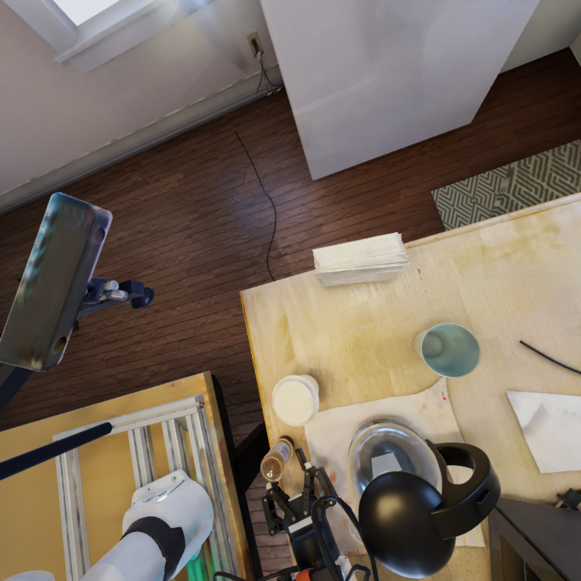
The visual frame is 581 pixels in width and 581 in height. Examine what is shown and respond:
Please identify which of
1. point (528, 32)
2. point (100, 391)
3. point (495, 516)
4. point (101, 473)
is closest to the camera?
point (495, 516)

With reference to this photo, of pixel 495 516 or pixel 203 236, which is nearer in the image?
pixel 495 516

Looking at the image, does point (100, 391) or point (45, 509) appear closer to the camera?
point (45, 509)

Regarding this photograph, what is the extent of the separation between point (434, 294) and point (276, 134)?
1594 mm

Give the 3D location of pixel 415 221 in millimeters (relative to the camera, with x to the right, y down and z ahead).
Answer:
(682, -377, 1401)

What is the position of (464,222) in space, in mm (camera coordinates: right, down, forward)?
(902, -352, 1337)

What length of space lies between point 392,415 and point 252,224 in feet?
4.53

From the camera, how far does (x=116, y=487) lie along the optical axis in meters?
0.71

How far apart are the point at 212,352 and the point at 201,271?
0.53 m

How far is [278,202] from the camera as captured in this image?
161.7cm

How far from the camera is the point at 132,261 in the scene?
6.009ft

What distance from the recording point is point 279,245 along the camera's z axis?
157.5 centimetres

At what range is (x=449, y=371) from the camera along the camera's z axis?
43.1cm

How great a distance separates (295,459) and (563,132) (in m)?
1.93

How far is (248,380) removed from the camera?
4.939 feet

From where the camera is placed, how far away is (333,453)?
0.54m

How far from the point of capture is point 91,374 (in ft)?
5.86
